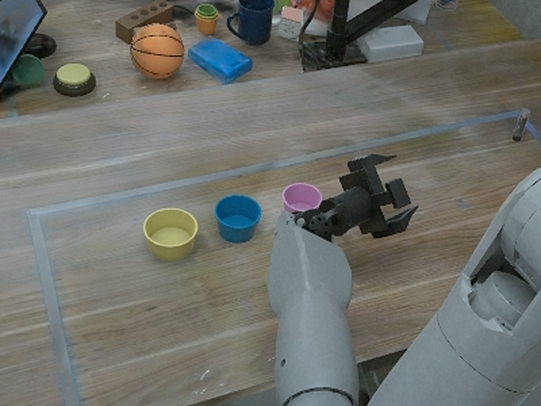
the yellow stacking cup @ x=177, y=232 distance to camera (metres)	1.46
more distant: the orange toy basketball @ x=153, y=52 or the blue stacking cup @ x=233, y=209	orange toy basketball
more remote of the blue block @ x=223, y=68 and the spot at pixel x=325, y=218	blue block @ x=223, y=68
greater camera distance (the spot at pixel x=179, y=298, the spot at pixel x=332, y=129)	spot at pixel x=332, y=129
camera-to-spot at pixel x=425, y=108 distance (metres)	1.77
d(the blue block @ x=223, y=68, the yellow stacking cup @ x=177, y=232) (metres)	0.53
less depth (the spot at pixel x=214, y=387 vs the spot at pixel x=125, y=4)	spot at pixel x=214, y=387
est. distance the blue stacking cup @ x=233, y=209 to the orange toy basketball @ x=153, y=52 (metres)	0.46
